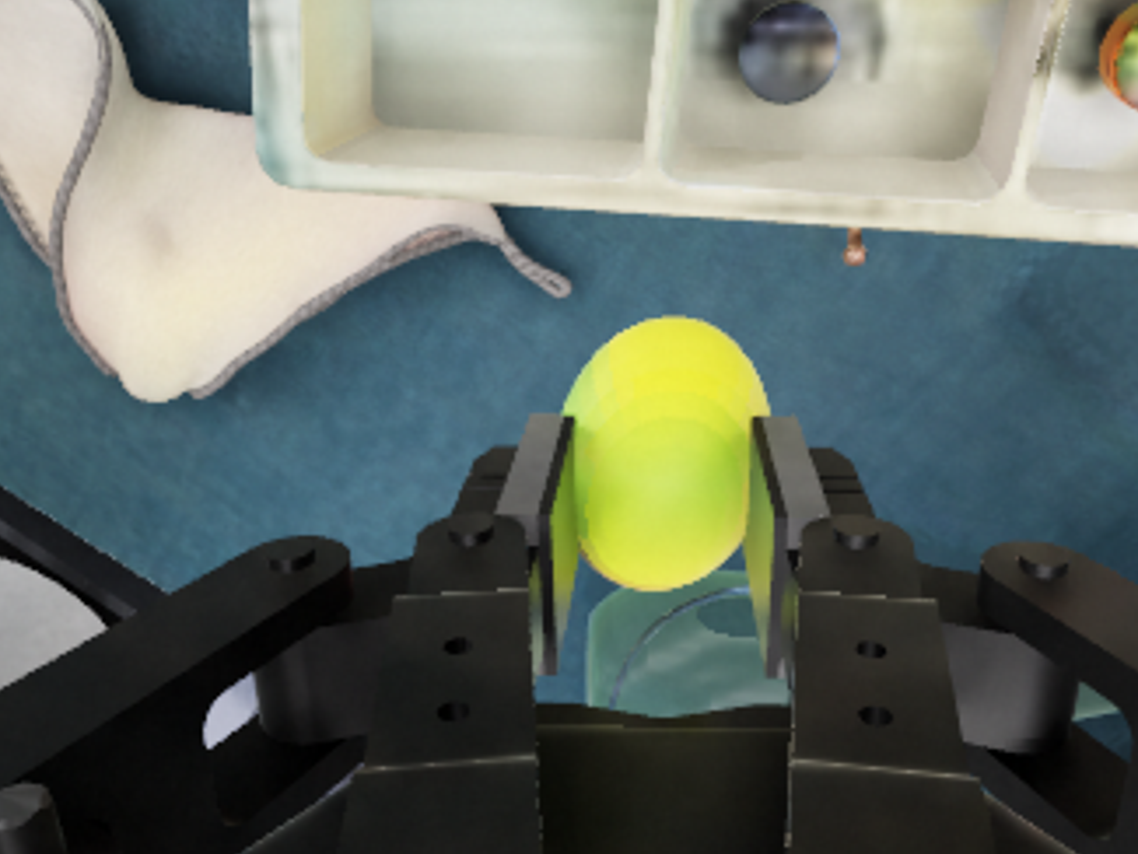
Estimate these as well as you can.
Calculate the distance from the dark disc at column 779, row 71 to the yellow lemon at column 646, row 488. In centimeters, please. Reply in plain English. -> Best guess: 8.4 cm.
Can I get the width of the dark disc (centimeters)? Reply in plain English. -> 1.7 cm wide.
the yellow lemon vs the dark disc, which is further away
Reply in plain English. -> My answer is the dark disc.
